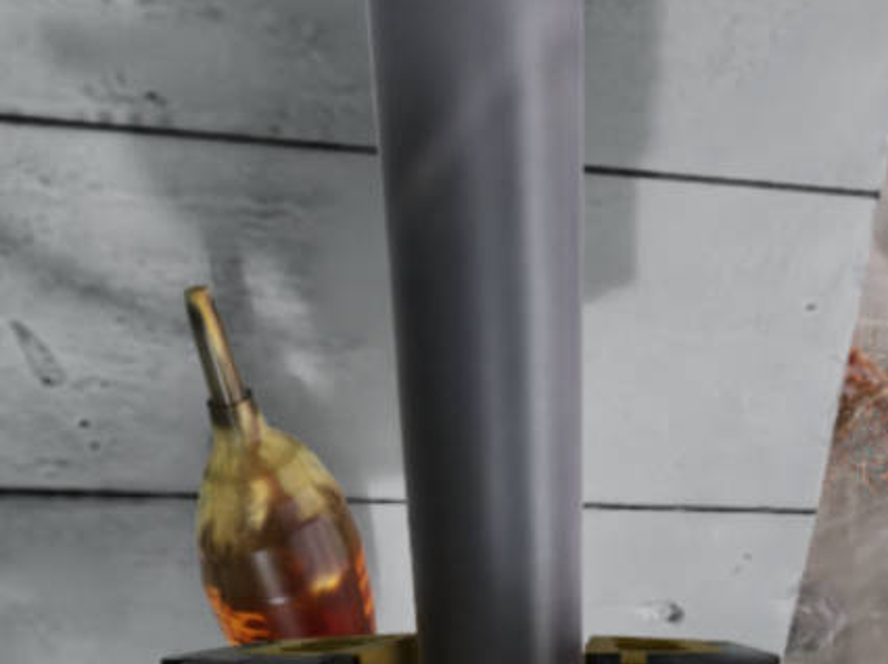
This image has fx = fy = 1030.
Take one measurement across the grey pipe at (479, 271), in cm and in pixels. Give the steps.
Physical span ≈ 2.9 cm
Edges: (387, 271), (582, 271)
Span in the image = 582 - 387 = 195 px
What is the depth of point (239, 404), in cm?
24.4
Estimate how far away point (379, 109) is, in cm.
14.0
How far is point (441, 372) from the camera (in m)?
0.149
